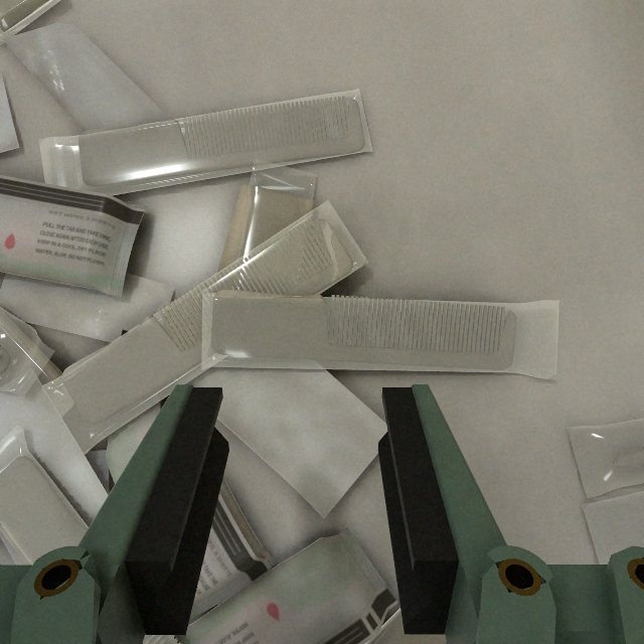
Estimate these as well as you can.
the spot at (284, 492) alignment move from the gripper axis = left: 1.2 cm / down: 8.9 cm
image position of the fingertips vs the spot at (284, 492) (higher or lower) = higher
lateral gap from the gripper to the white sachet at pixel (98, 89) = left: 10.6 cm
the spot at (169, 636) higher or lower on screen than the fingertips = lower
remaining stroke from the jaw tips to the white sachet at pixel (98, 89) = 16.5 cm
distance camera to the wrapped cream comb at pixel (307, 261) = 21.8 cm
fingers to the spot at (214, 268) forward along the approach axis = 11.6 cm
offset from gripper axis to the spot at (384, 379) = right: 3.4 cm / down: 4.7 cm
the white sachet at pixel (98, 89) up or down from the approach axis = up
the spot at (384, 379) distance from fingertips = 10.4 cm
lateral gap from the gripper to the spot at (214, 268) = left: 4.7 cm
